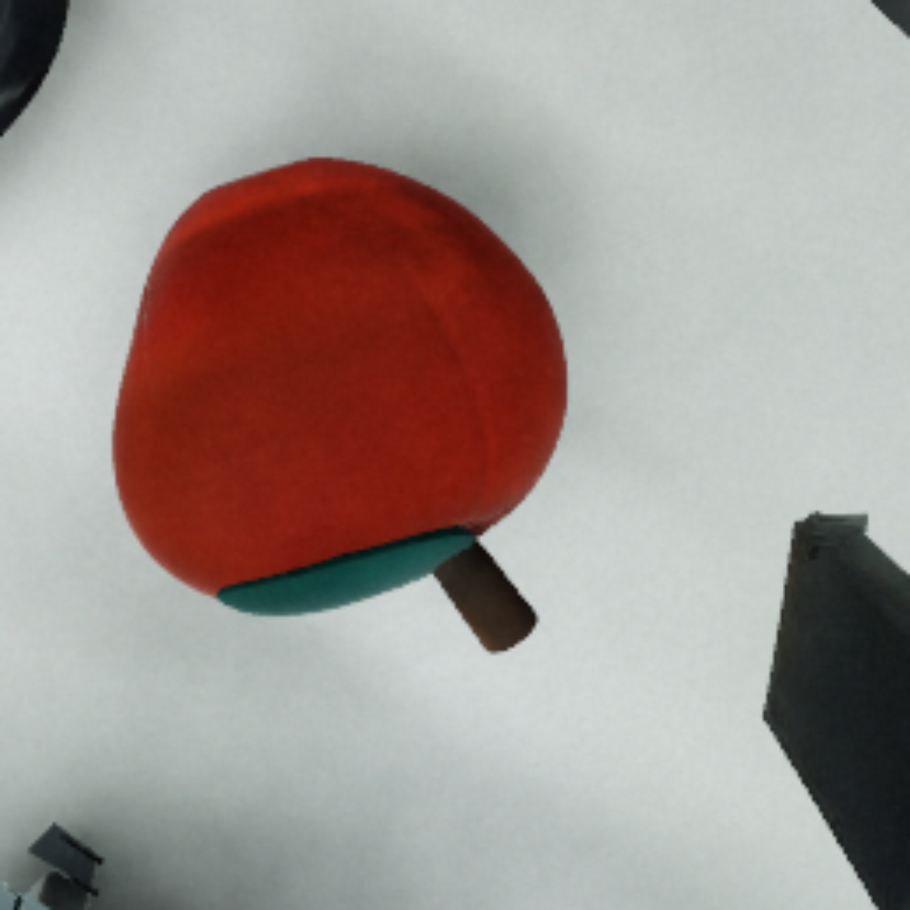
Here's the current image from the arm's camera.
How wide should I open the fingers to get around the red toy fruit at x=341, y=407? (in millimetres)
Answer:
Looks like 72 mm.
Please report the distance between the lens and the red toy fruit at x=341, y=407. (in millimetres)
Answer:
It's 155 mm away.
